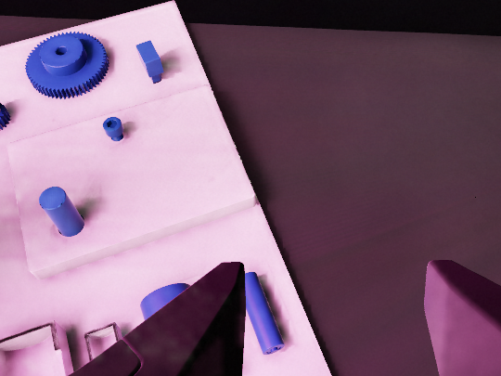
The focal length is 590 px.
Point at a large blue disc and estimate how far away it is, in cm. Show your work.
Location: (70, 57)
Edge pixels: (31, 83), (103, 47)
Apparent span = √((103 − 31)² + (83 − 47)²) = 80 px
Real span ≈ 6.2 cm
Distance = focal length × real span / apparent span = 590 × 6.2 / 80 = 45.7 cm
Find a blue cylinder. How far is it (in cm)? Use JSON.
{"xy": [51, 206], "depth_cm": 35.4}
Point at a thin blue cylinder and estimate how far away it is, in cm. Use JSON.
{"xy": [271, 343], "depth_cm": 34.7}
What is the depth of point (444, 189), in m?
0.425
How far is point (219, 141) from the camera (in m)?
0.422
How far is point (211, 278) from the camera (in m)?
0.097
